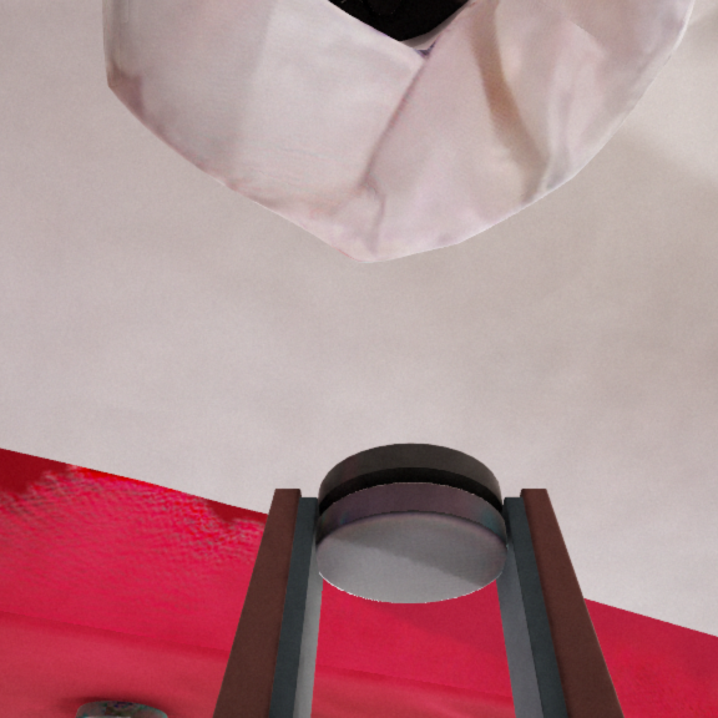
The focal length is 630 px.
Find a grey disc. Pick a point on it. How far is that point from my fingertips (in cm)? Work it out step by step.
Where the fingertips would meet: pixel (410, 534), depth ≈ 11.2 cm
Grey disc: pixel (425, 507), depth ≈ 9.5 cm
Ahead = object depth - fingertip depth = 9.5 - 11.2 = -1.7 cm
Right of the fingertips ≈ 0.2 cm
Down from the fingertips ≈ -0.9 cm
Total distance = sqrt(ahead^2 + right^2 + down^2) = sqrt((-1.7)^2 + 0.2^2 + (-0.9)^2) = 1.9 cm
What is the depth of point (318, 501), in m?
0.110
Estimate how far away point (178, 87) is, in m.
0.350
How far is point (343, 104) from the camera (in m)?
0.417
